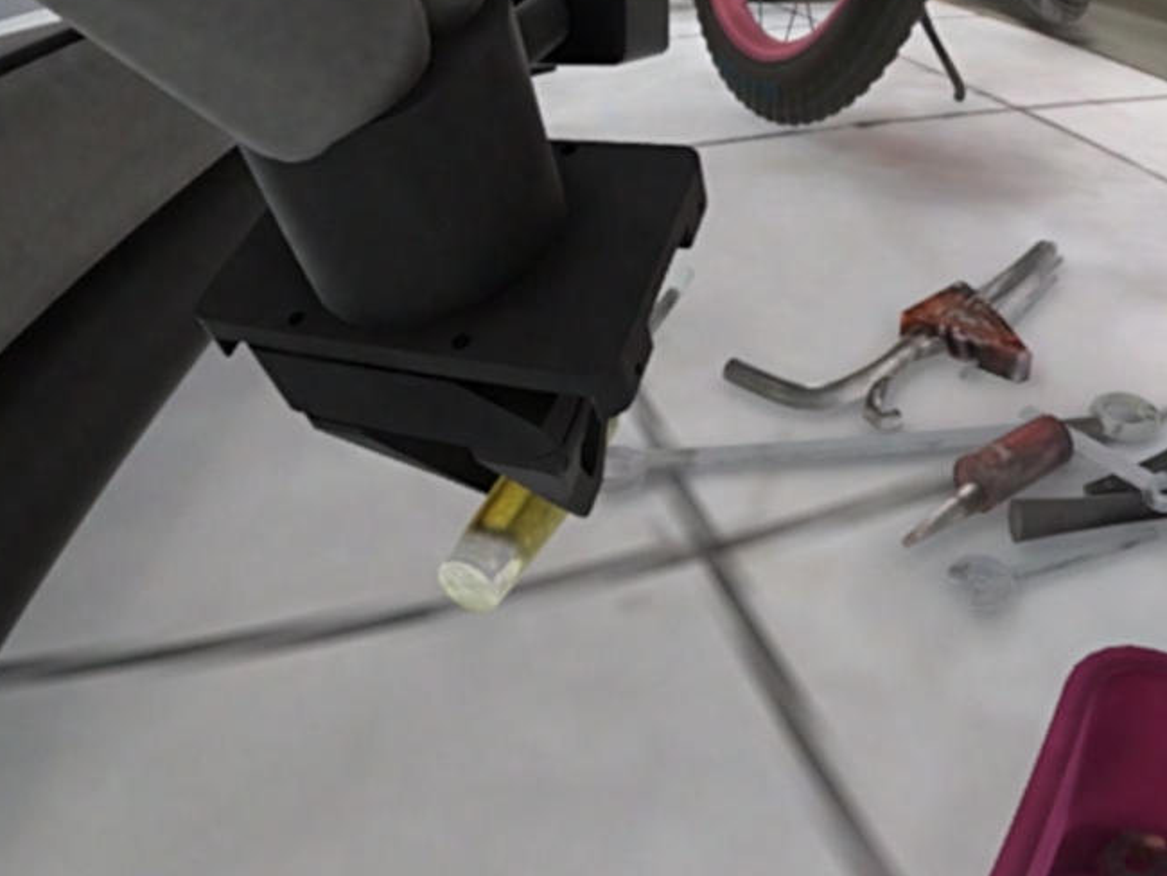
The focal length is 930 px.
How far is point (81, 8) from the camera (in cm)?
11.1
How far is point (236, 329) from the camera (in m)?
0.179
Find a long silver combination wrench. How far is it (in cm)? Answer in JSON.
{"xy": [675, 455], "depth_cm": 36.6}
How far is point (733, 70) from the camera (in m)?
0.805
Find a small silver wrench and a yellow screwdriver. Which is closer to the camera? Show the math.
Small silver wrench: at (999, 568), depth ≈ 29.6 cm
Yellow screwdriver: at (514, 521), depth ≈ 22.8 cm
Comparison: 22.8 < 29.6
Closer: yellow screwdriver
